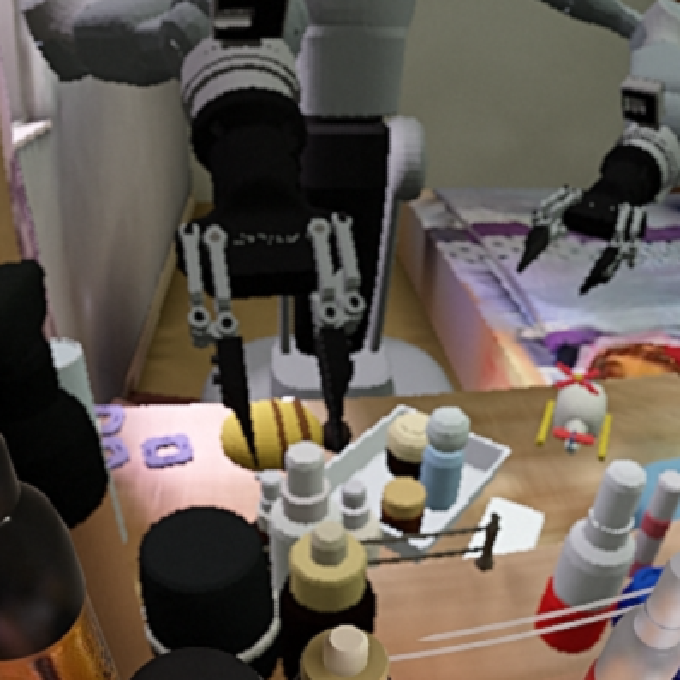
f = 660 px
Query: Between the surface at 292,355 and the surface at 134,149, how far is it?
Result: Straight line: 6.9 centimeters.
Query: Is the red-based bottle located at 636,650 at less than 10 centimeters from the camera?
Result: No.
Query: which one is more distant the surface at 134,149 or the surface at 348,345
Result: I think the surface at 348,345.
